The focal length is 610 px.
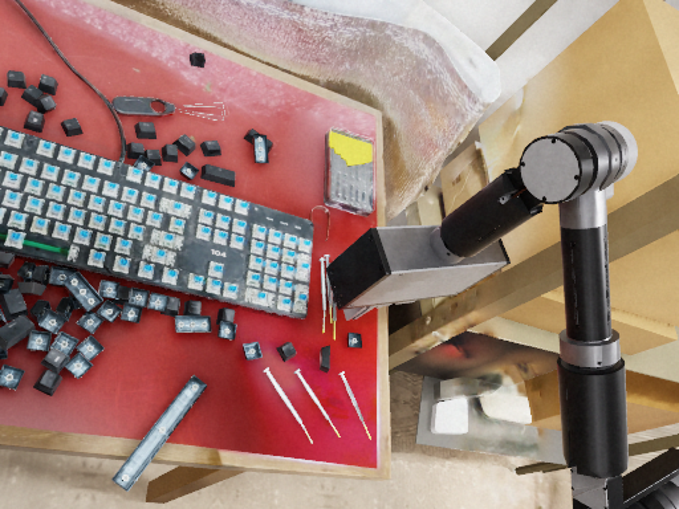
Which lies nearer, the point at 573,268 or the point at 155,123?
the point at 573,268

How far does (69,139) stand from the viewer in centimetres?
64.8

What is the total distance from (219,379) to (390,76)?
1.670ft

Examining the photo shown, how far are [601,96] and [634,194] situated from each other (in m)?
0.146

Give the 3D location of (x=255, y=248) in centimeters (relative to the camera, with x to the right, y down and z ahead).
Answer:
(-9.4, -0.7, 67.7)

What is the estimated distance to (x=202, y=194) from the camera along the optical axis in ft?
2.216

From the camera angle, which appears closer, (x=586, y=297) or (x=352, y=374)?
(x=586, y=297)

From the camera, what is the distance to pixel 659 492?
57.2 centimetres

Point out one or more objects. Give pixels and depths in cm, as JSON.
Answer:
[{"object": "upturned spacebar keycap", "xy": [133, 468], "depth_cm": 53.8}, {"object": "long black keycap", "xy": [227, 174], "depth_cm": 72.1}, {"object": "keyboard", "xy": [131, 236], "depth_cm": 61.6}]

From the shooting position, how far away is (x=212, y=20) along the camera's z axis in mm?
808

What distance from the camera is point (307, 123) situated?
2.739 feet

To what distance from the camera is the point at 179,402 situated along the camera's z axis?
583mm

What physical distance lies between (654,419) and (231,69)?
4.045 ft

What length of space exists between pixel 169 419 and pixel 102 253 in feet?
0.563

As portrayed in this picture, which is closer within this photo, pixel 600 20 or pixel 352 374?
pixel 352 374

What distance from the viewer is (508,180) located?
1.545 feet

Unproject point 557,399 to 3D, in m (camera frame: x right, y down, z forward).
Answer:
(0.499, 0.332, 1.393)

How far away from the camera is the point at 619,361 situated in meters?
0.507
